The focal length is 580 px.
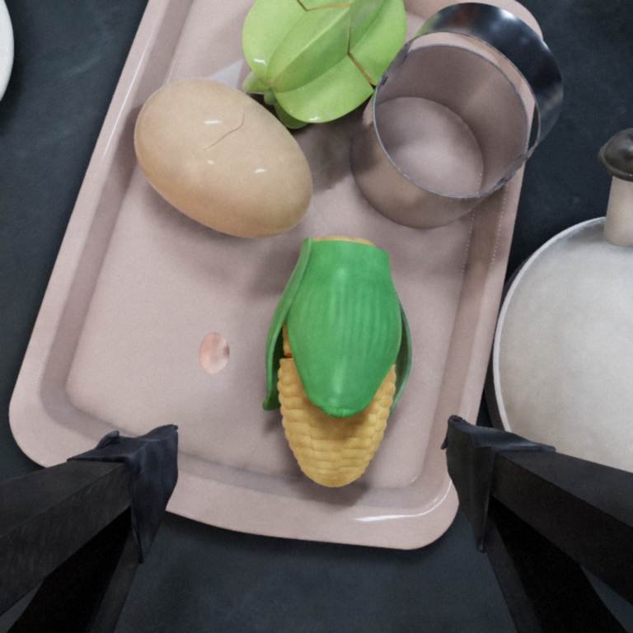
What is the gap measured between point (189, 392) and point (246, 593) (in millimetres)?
68

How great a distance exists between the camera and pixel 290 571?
0.20 metres

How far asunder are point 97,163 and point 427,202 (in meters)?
0.11

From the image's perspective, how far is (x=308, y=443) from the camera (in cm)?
17.0

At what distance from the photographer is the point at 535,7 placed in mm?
253

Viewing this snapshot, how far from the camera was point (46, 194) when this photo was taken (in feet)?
0.66

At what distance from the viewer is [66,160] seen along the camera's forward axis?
205 millimetres

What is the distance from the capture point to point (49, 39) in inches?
8.32

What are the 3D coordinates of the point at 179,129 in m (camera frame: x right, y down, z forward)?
(-0.040, -0.054, 0.169)

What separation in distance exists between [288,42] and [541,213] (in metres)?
0.12

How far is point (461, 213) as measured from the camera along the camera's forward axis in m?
0.21

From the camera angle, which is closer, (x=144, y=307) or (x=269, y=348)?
(x=269, y=348)

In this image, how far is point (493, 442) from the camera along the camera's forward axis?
0.388 ft

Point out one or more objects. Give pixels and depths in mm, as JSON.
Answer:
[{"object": "corn", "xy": [350, 324], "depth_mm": 164}, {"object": "steel biscuit cutter", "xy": [463, 67], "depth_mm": 208}, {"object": "light brown egg", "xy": [241, 189], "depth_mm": 172}]

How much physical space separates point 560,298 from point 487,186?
0.184ft

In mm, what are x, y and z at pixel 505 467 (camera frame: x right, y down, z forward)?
(35, 28, 107)

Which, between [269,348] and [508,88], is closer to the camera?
[269,348]

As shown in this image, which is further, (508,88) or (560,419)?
(508,88)
